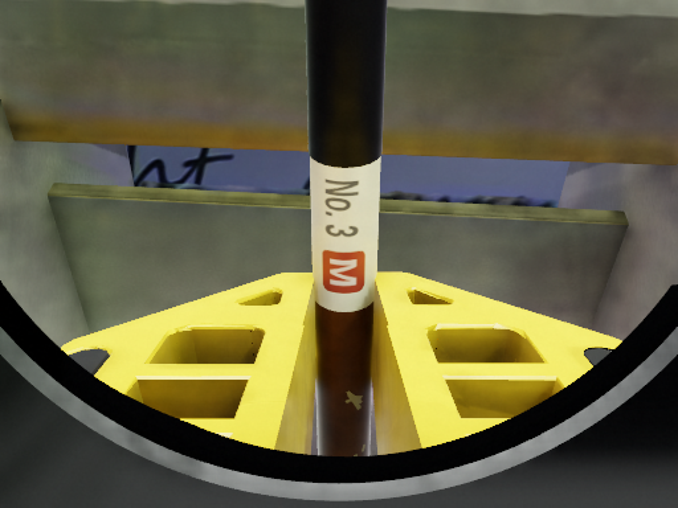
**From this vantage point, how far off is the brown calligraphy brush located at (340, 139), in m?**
0.083

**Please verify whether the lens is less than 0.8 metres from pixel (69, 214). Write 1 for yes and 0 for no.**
1

